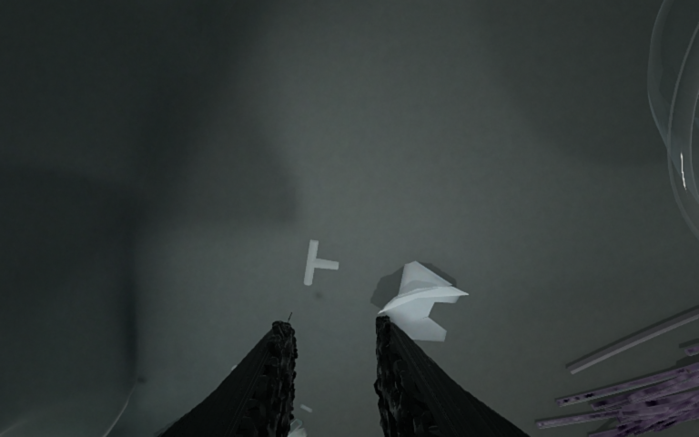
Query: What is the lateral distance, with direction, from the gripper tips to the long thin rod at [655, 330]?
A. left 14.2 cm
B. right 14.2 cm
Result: B.
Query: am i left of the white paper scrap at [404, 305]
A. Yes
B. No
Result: A.
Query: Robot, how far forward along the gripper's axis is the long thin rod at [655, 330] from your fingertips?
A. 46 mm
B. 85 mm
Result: A.
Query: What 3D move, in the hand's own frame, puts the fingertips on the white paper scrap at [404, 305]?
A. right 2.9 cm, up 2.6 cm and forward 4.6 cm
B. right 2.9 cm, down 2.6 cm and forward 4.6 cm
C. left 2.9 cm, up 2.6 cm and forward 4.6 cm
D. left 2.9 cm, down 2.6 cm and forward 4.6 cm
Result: B.
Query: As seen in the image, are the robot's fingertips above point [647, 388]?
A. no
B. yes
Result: B.
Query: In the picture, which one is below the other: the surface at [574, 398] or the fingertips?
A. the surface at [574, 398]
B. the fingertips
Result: A.
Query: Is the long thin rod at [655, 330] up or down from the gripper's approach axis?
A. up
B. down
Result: B.
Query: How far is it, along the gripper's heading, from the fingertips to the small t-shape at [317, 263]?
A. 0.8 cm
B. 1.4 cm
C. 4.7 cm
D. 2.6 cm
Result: C.
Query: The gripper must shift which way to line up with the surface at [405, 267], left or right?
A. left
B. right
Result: B.
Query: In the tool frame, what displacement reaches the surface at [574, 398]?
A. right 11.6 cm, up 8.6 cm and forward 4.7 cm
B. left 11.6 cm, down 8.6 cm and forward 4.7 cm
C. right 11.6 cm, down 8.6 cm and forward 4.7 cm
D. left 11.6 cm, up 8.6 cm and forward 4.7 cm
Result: C.
